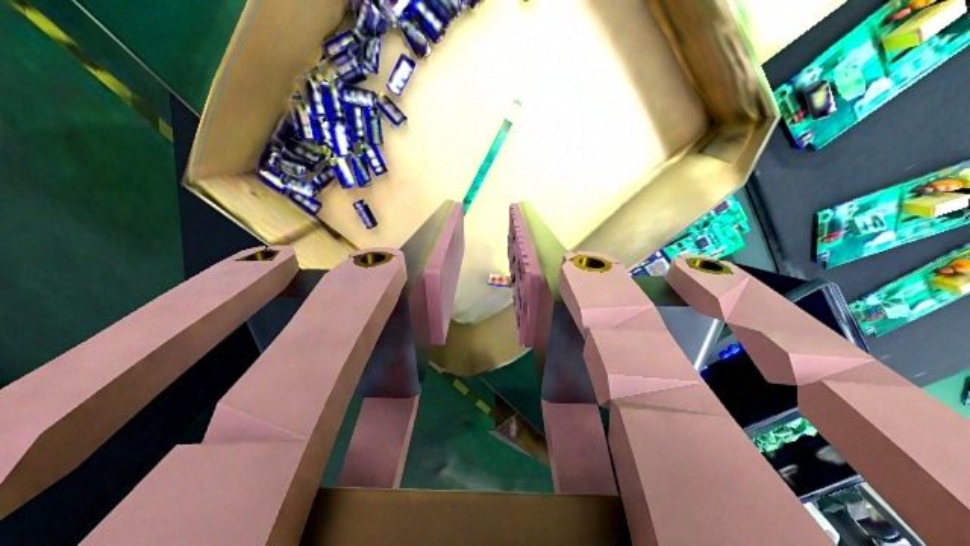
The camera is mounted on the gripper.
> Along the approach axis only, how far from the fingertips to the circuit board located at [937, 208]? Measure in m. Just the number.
0.065
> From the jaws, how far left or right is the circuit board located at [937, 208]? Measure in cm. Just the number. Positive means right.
+25.8
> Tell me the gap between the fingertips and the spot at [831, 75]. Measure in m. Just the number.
0.202
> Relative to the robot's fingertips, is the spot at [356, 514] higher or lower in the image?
Lower
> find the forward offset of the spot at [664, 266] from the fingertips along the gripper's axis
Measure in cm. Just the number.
7.1
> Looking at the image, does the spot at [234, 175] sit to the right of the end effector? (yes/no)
No
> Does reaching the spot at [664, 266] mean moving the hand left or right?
right
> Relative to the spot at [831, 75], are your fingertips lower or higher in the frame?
Lower
